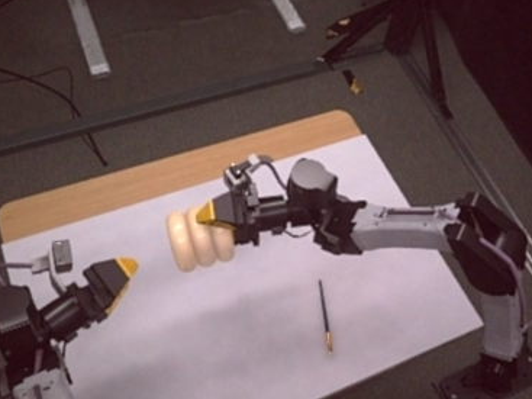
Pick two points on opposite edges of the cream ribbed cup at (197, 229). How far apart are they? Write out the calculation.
True size ≈ 10.1 cm
Edges: (192, 206), (207, 266)
Size in pixels = √((207 − 192)² + (266 − 206)²) = 62 px
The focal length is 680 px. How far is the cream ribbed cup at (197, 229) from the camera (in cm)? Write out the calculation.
Distance = focal length × true size / size in pixels = 680 × 10.1 / 62 = 110.8 cm
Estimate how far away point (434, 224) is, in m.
0.976
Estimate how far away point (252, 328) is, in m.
1.270
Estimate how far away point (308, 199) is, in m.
1.061
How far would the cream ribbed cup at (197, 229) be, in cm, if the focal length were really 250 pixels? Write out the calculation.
Distance = focal length × true size / size in pixels = 250 × 10.1 / 62 = 40.7 cm
